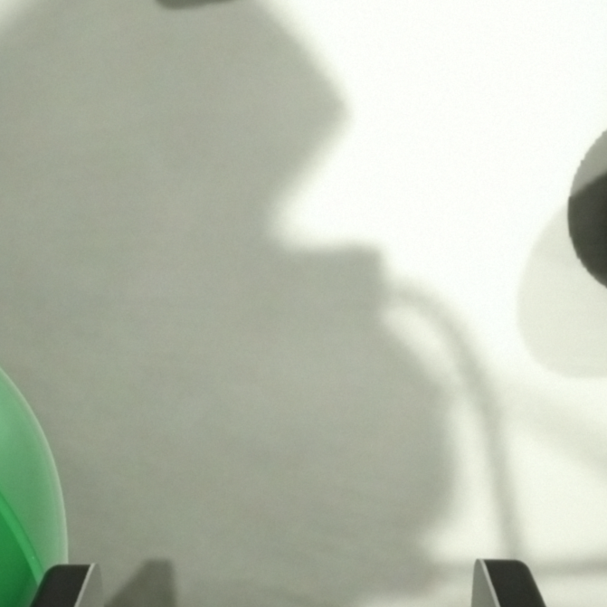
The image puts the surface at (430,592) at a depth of 26.0 cm.
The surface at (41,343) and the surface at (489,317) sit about 12.9 cm from each other.
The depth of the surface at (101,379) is 23.5 cm.
